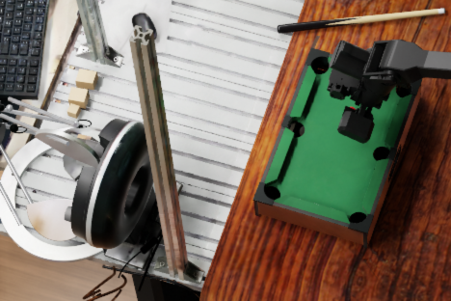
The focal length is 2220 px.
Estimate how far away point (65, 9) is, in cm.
452.9
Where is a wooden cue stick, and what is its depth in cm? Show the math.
Position in the image: (357, 19)
Edge pixels: (277, 29), (445, 12)
Apparent size = √((445 - 277)² + (29 - 12)²) = 169 px
True size ≈ 34.0 cm
Depth = focal length · true size / apparent size = 2220 · 34.0 / 169 = 446.6 cm
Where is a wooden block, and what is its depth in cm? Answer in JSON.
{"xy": [76, 95], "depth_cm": 438.8}
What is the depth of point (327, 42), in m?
4.462
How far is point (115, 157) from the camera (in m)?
4.061
